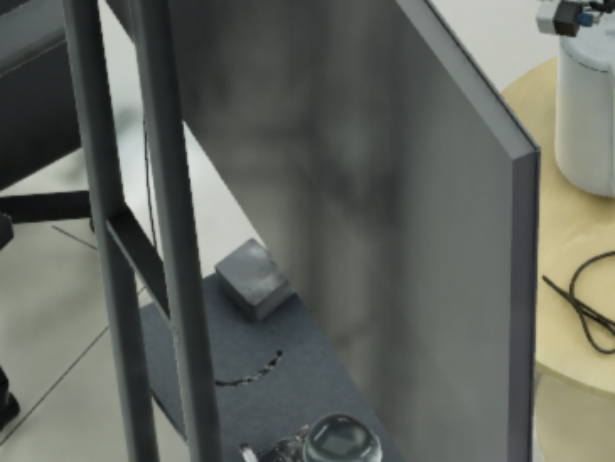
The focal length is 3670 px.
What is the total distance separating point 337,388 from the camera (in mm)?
4484

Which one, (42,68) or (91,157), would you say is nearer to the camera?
(91,157)

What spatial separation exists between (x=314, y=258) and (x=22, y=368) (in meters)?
1.377

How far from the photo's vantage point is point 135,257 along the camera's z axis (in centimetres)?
412.7

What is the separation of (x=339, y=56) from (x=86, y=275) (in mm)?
1796

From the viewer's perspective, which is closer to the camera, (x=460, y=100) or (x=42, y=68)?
(x=460, y=100)

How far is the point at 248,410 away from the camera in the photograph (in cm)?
446.5

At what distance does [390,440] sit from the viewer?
14.535ft

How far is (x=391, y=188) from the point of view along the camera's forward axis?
3648 millimetres

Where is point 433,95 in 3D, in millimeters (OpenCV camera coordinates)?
(118, -127, 3431)

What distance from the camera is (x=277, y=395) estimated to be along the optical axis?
447.9cm

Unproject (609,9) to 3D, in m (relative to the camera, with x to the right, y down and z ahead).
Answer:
(0.347, -0.255, 4.217)

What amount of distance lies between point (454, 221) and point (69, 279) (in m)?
1.941

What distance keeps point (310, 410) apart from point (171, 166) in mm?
719

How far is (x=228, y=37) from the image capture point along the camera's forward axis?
3.975 m

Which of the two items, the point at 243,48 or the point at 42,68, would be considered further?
the point at 42,68

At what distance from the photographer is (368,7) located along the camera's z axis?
3511 mm
